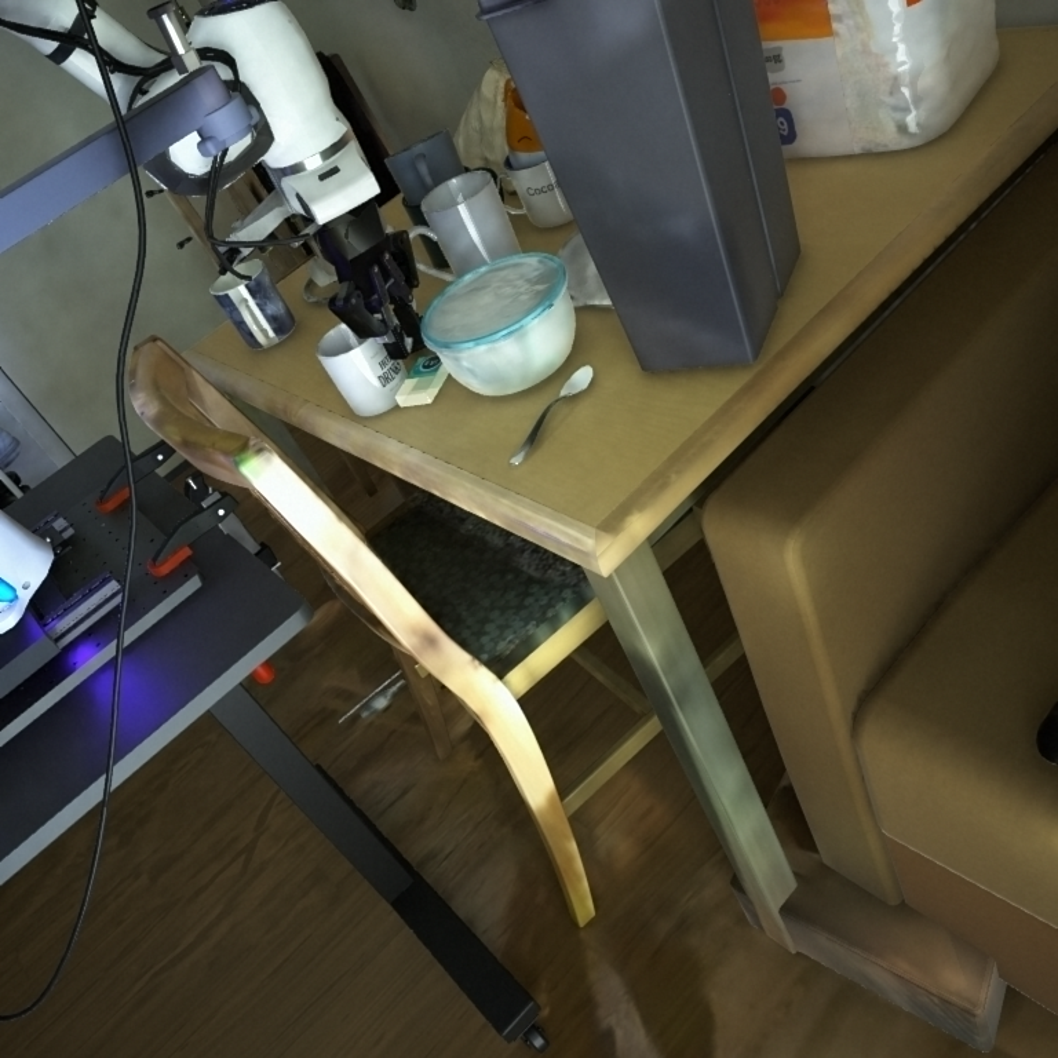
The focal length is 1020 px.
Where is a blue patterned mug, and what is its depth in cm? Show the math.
Pixel: (270, 314)
Edge pixels: (230, 320), (277, 290)
Size in pixels = sqrt((277 - 230)^2 + (320 - 290)^2) = 56 px
Physical size: about 7.3 cm
Depth = focal length * physical size / size in pixels = 1020 * 7.3 / 56 = 133.0 cm
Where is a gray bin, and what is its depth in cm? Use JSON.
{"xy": [657, 164], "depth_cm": 80.2}
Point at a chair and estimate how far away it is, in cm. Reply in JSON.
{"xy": [482, 608], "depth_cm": 128.9}
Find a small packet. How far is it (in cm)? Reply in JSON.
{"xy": [422, 393], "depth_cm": 107.9}
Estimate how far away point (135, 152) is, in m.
0.512
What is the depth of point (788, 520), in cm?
85.4
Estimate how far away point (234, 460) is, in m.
0.947
